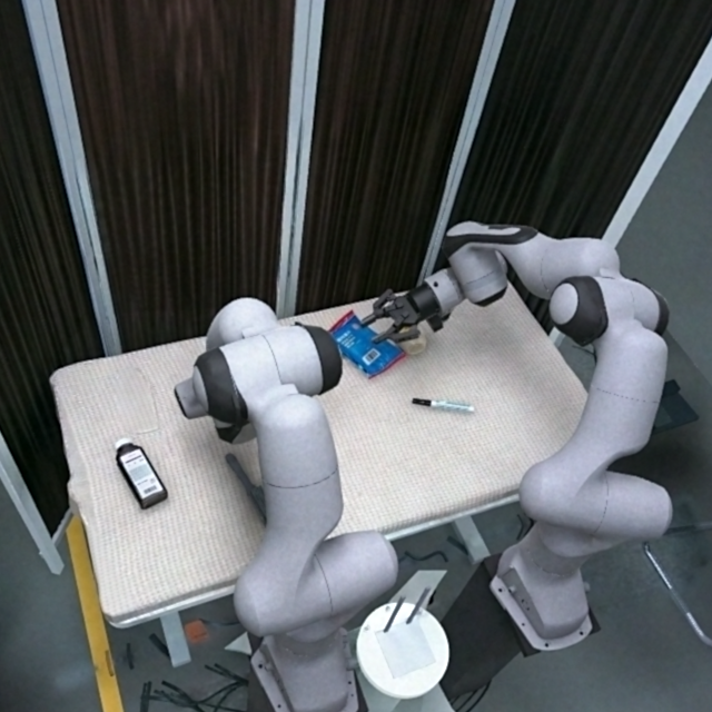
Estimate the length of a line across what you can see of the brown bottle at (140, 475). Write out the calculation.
Real size ≈ 15.0 cm
Edge pixels: (123, 443), (156, 505)
Size in pixels = √((156 - 123)² + (505 - 443)²) = 70 px
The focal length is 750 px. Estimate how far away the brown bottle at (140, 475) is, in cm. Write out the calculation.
Distance from the camera = focal length · real size / size in pixels = 750 · 15.0 / 70 = 160.7 cm
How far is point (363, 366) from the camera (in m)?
1.800
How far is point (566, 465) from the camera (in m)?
1.235
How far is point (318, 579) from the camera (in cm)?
108.2
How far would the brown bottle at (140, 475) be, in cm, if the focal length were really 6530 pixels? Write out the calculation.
Distance from the camera = focal length · real size / size in pixels = 6530 · 15.0 / 70 = 1399.3 cm
